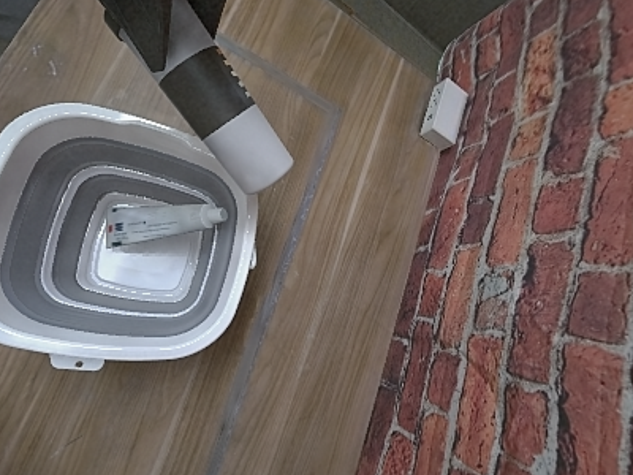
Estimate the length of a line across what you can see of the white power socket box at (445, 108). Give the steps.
True span ≈ 14.7 cm
Edges: (435, 145), (453, 82)
Apparent span = sqrt((453 - 435)^2 + (145 - 82)^2) = 66 px
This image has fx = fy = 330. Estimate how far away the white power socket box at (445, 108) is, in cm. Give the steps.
Distance from the camera = focal length * true span / apparent span = 330 * 14.7 / 66 = 73.5 cm
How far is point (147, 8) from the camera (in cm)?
21.7
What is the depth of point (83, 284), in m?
0.443
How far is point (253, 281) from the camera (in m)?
0.570
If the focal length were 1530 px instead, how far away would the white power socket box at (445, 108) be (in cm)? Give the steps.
Distance from the camera = focal length * true span / apparent span = 1530 * 14.7 / 66 = 340.8 cm
